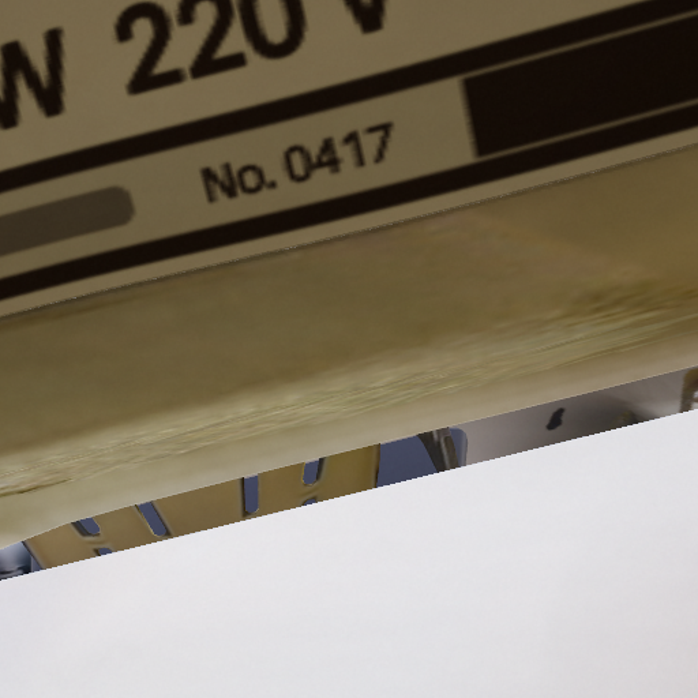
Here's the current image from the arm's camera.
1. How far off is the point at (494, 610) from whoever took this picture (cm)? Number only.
38.0
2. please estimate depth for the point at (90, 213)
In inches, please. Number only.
5.0
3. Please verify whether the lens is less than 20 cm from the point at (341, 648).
nope
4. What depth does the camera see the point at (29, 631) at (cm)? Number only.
44.4
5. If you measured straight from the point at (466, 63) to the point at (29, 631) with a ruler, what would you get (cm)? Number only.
37.6
